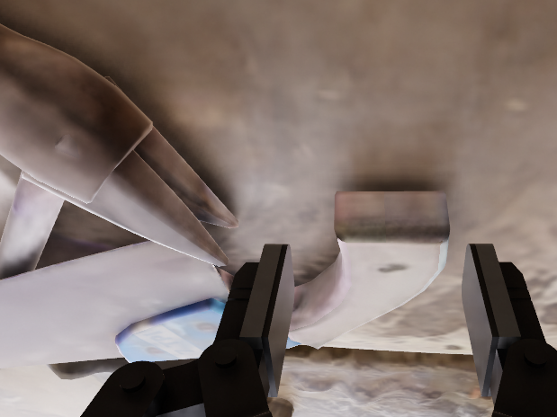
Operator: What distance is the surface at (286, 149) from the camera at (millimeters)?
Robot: 182 millimeters
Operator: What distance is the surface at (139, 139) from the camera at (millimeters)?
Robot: 160 millimeters
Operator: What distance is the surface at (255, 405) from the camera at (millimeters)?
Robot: 115 millimeters
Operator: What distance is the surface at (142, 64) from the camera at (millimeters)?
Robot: 170 millimeters
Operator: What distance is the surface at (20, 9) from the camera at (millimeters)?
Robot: 167 millimeters
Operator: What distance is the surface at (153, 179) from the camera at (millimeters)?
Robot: 167 millimeters
